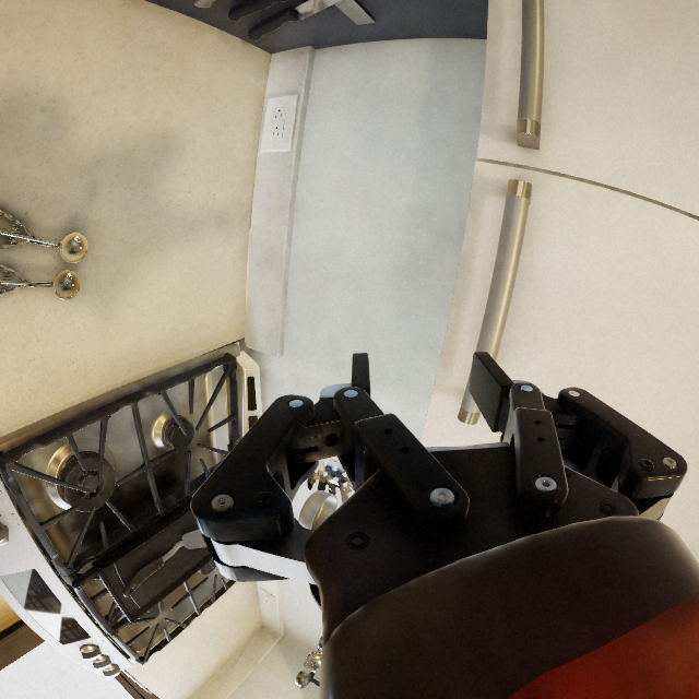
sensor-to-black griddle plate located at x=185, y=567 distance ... 68.7 centimetres.
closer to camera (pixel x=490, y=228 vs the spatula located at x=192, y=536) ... Pixel x=490, y=228.
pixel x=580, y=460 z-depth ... 11.2 centimetres.
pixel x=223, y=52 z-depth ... 48.0 centimetres.
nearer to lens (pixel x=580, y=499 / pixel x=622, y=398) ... Pixel x=580, y=499.
